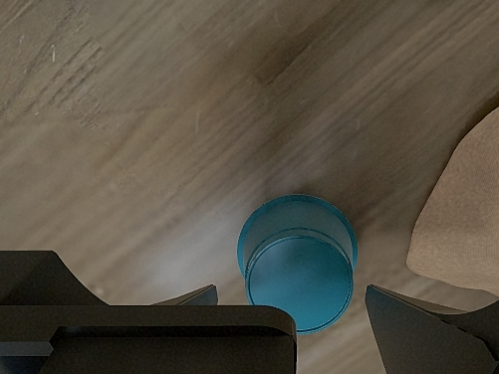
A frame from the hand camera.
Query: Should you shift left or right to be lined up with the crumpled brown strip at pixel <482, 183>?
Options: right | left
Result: right
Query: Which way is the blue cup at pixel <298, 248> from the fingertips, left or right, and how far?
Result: 0.3 centimeters to the right.
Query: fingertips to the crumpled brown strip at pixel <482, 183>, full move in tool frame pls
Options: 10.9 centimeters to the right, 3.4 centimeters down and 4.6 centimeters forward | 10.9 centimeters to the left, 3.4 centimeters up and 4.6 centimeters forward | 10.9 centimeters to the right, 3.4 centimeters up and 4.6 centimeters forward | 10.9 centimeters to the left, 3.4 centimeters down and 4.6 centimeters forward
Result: 10.9 centimeters to the right, 3.4 centimeters up and 4.6 centimeters forward
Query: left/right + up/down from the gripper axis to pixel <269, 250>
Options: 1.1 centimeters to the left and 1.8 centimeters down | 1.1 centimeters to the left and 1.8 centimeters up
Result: 1.1 centimeters to the left and 1.8 centimeters up
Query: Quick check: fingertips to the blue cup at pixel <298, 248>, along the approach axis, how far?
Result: 1.0 centimeters.
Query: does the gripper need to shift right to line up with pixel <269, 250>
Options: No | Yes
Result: No
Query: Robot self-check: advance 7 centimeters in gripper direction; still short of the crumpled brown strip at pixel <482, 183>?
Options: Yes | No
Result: No
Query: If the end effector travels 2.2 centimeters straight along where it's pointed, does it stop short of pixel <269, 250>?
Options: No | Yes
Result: No
